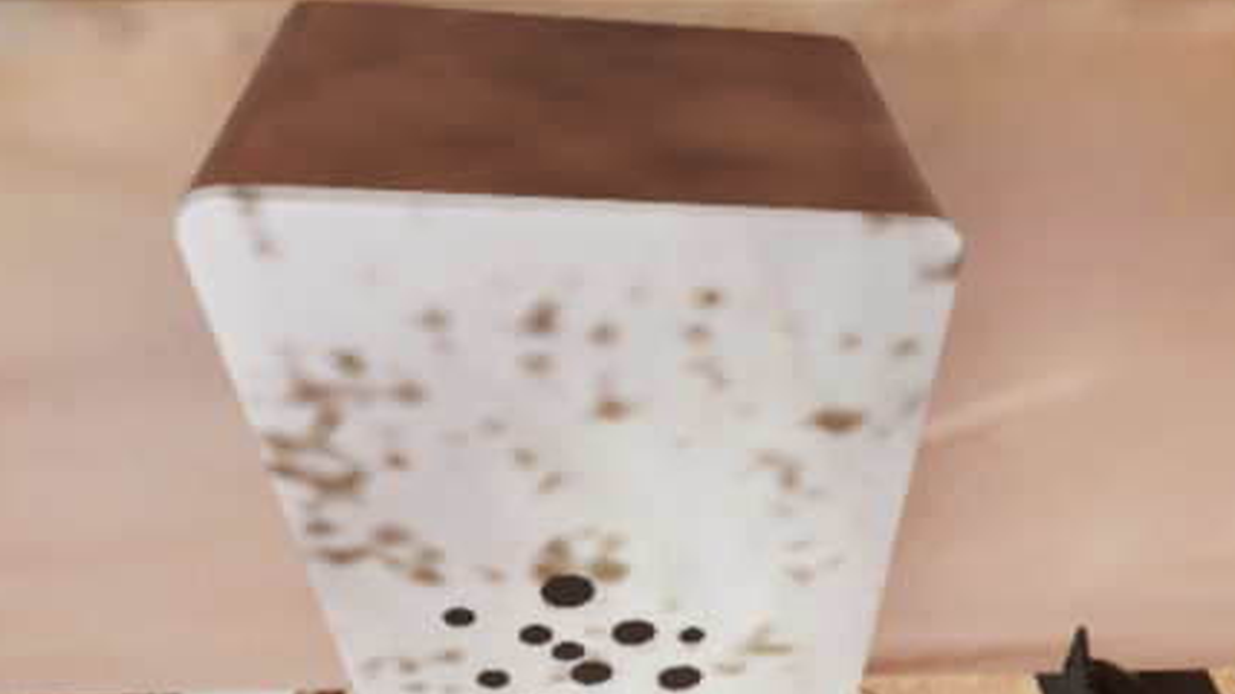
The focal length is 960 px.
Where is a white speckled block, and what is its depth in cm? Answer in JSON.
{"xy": [568, 545], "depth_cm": 9.7}
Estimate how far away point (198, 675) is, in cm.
16.9
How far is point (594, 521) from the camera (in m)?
0.095
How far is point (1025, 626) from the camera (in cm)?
18.2
